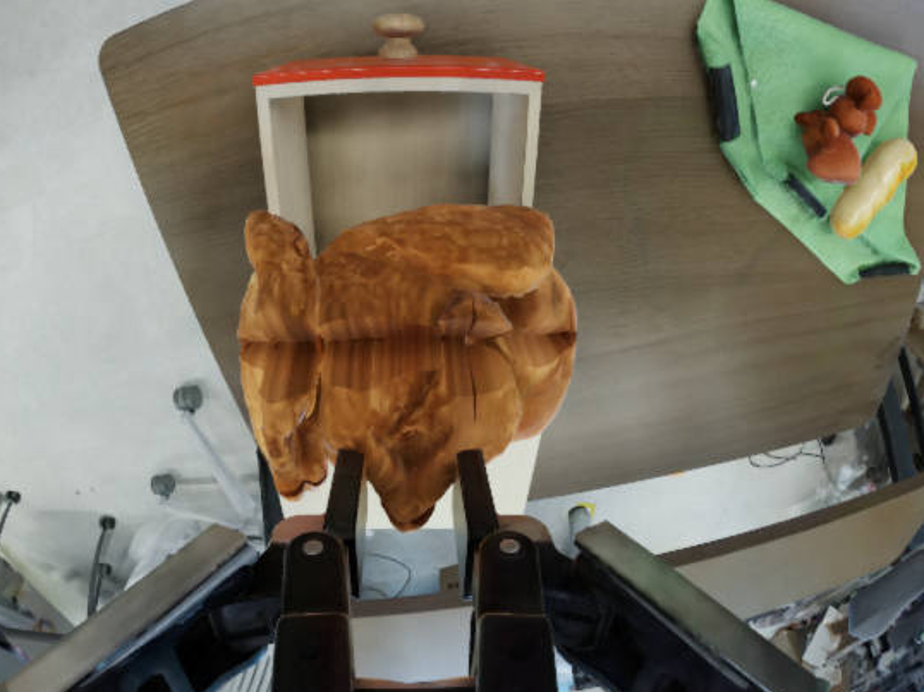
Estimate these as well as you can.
(1) wrist cam: the yellow bread roll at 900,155 above or below the jaws' center line, how far
(Unit: millimetres) Spell it out.
Solution: one hundred thirty-four millimetres up
(2) How far should I advance the hand so its fingertips are level with the yellow bread roll (millimetres)? Spell it out.
Solution: one hundred fifty-nine millimetres
(3) Do you know how far the fingertips are from the reddish-brown plush toy at 857,102 (millimetres)? Spell it out.
Solution: three hundred thirty-six millimetres
(4) does the gripper need to shift right to line up with the yellow bread roll
Return a boolean.
Solution: true
